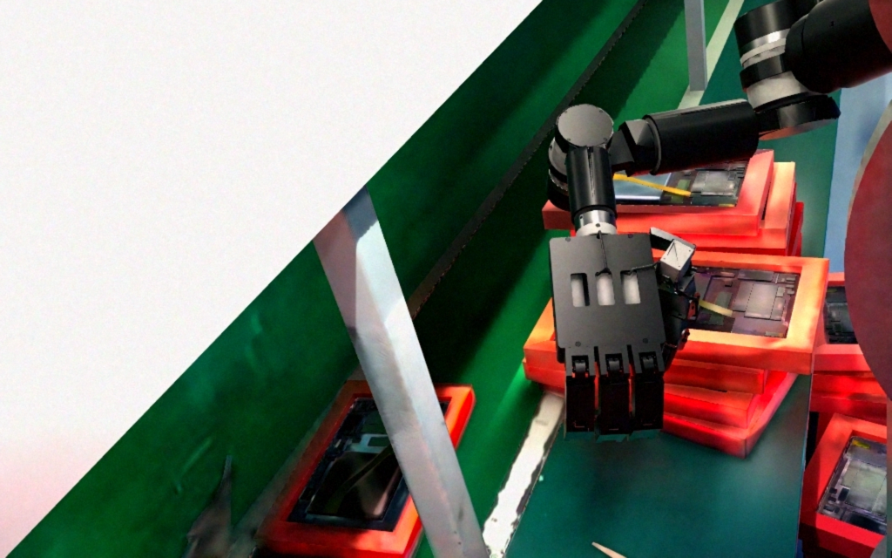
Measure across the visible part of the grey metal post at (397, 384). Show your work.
True size ≈ 6.1 cm
Endpoints: (372, 394), (429, 373)
Size in the image = sqrt((429 - 372)^2 + (394 - 373)^2) = 61 px
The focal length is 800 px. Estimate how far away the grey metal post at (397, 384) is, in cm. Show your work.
Depth = focal length * true size / size in the image = 800 * 6.1 / 61 = 80.0 cm
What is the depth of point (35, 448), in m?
0.399
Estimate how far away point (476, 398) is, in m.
1.265
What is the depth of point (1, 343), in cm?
38.1
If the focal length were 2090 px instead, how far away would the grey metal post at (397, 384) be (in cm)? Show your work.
Depth = focal length * true size / size in the image = 2090 * 6.1 / 61 = 209.0 cm
